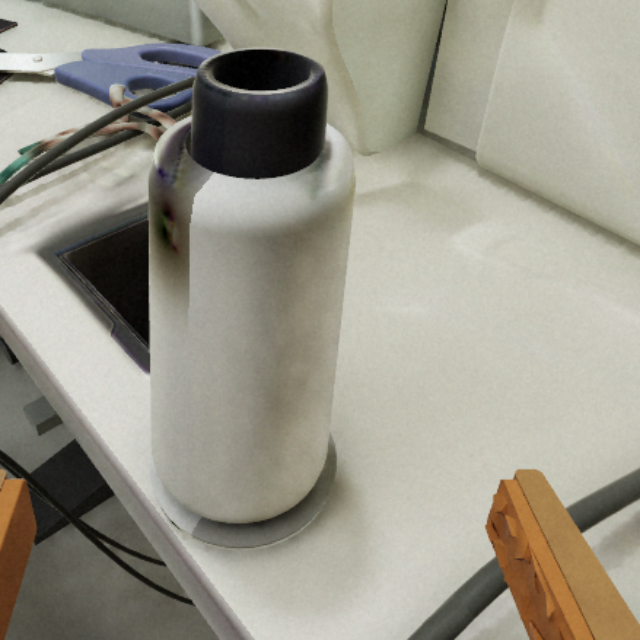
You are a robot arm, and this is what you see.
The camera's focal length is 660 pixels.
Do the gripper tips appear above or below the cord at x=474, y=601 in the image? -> Above.
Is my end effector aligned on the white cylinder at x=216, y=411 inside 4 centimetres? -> Yes.
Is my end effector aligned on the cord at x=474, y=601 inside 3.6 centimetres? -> No.
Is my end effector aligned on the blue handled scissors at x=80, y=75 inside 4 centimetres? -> No.
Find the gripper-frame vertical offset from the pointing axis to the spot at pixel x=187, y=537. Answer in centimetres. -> Down by 6.9 centimetres.
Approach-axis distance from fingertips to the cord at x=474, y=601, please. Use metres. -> 0.016 metres.
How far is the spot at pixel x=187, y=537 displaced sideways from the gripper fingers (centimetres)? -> Left by 1.6 centimetres.
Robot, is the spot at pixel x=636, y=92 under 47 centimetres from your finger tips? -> Yes.
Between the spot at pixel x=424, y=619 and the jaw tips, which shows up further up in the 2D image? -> The jaw tips.
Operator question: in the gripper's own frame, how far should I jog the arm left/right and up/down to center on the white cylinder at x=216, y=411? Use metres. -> Left by 0.008 metres, down by 0.018 metres.
